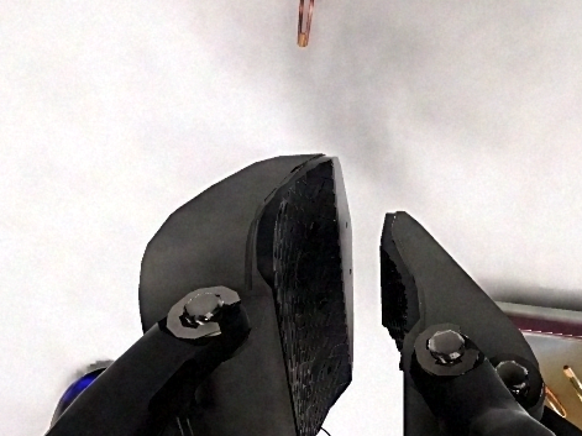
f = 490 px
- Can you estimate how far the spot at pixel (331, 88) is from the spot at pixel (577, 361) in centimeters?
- approx 14.8 centimeters
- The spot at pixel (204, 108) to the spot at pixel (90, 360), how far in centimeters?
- Close to 13.2 centimeters.
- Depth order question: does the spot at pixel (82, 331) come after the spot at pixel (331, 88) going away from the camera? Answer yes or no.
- Yes.
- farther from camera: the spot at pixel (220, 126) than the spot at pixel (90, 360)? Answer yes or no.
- No.
